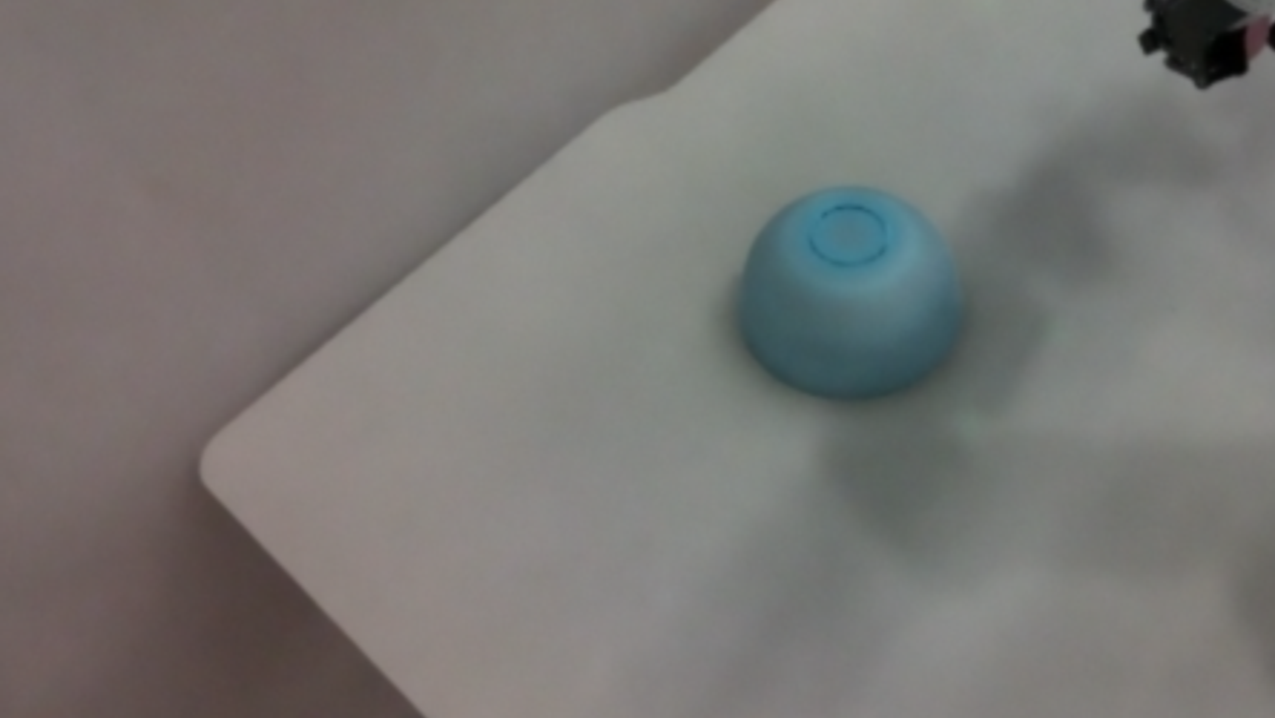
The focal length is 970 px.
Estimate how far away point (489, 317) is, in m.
0.67
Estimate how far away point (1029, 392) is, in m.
0.60
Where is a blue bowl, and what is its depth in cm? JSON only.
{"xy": [814, 305], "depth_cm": 57.9}
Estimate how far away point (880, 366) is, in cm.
59.0
